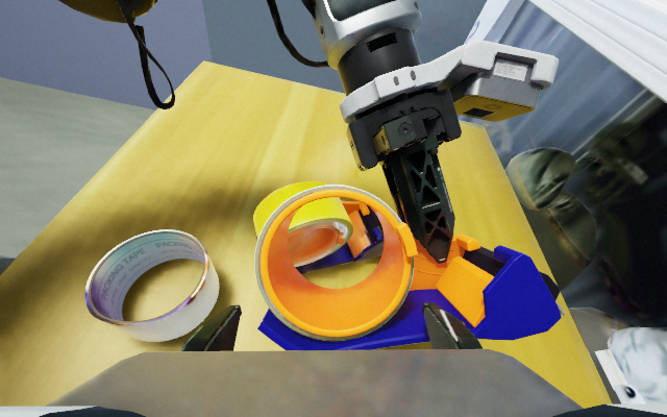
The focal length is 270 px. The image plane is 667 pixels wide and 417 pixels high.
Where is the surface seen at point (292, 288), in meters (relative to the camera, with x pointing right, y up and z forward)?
(-0.024, -0.046, 0.156)

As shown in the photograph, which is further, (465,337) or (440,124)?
(440,124)

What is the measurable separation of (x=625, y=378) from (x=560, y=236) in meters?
0.30

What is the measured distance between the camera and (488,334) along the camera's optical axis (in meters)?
0.13

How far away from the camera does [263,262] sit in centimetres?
12.9

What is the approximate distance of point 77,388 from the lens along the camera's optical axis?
0.02m

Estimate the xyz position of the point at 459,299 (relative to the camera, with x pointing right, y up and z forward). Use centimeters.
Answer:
(7.0, -5.1, 15.1)

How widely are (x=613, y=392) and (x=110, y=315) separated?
2.065 feet

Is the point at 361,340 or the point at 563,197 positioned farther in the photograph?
the point at 563,197

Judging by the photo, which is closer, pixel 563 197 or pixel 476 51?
pixel 476 51

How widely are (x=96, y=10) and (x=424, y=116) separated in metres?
0.21

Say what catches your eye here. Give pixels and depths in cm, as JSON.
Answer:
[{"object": "white roll", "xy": [129, 255], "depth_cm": 23.9}]

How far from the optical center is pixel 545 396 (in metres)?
0.02

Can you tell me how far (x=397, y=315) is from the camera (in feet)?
0.50

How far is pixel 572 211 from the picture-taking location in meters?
0.58

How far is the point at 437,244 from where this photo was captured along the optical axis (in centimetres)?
17.4

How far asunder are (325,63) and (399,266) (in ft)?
0.49

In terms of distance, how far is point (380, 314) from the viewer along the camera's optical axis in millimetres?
132
